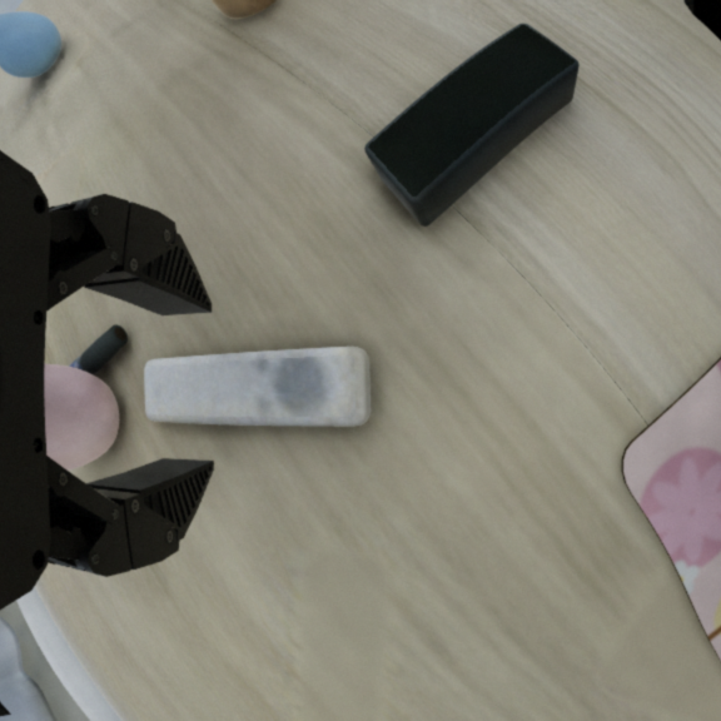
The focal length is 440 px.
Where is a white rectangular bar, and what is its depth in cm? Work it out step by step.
Position in the image: (304, 401)
Endpoints: (257, 352), (257, 425)
Span in the image = 425 - 352 = 73 px
True span ~ 3.8 cm
Distance = focal length * true span / span in the image = 440 * 3.8 / 73 = 22.9 cm
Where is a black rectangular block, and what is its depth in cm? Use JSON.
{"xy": [493, 125], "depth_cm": 17.3}
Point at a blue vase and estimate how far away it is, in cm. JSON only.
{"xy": [28, 56], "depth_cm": 32.0}
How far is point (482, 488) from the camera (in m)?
0.199
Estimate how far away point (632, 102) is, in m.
0.181
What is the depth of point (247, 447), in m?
0.240
